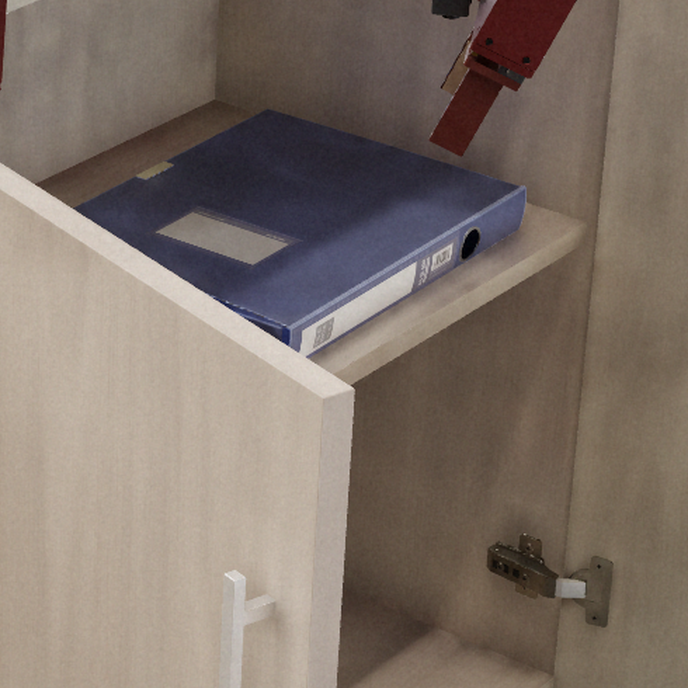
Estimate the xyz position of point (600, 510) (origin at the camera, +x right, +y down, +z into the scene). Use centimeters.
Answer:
(20.3, 13.2, 276.8)

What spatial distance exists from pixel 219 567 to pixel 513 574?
1178mm

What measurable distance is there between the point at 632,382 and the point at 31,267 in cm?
104.7

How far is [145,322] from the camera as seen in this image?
1663 millimetres

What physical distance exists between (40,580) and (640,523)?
40.52 inches

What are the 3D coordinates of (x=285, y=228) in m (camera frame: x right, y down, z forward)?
(-0.043, -0.085, 2.549)

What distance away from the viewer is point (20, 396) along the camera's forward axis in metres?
1.78

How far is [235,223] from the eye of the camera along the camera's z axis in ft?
8.37

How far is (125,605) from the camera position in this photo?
1741mm

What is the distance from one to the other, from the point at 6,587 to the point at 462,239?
81.1 centimetres

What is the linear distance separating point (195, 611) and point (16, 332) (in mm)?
181

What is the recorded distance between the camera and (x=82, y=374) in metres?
1.72

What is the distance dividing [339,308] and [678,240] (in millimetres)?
328

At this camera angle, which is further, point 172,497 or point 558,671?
point 558,671

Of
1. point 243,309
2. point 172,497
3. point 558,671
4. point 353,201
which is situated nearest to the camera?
point 172,497

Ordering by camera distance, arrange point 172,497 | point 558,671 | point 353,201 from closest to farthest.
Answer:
point 172,497 → point 353,201 → point 558,671

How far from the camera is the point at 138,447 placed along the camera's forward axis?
1.70 m

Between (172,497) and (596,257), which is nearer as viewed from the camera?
(172,497)

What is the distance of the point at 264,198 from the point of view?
2.60 meters

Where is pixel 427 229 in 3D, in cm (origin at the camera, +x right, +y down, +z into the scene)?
(6.1, -8.4, 255.8)

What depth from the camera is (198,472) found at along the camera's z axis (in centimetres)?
165.6

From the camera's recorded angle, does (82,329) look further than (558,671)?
No

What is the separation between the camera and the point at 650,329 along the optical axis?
268.4 cm
